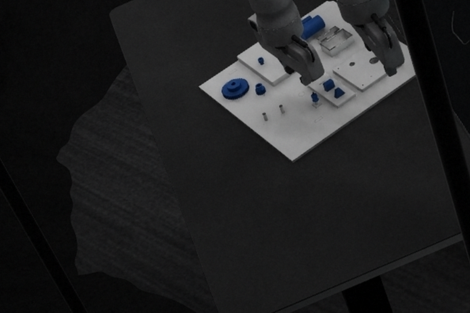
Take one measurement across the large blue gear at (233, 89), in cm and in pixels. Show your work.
Actual size ≈ 6.3 cm
Edges: (222, 94), (248, 83)
Size in the image = √((248 - 222)² + (94 - 83)²) = 28 px
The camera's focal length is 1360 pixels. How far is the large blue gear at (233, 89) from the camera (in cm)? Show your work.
Distance from the camera = focal length × actual size / size in the image = 1360 × 6.3 / 28 = 306.0 cm
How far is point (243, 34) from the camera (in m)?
3.217
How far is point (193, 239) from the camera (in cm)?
275.0
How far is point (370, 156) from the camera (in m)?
2.766
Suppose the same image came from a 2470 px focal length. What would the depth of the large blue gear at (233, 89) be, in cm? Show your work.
Distance from the camera = focal length × actual size / size in the image = 2470 × 6.3 / 28 = 555.8 cm
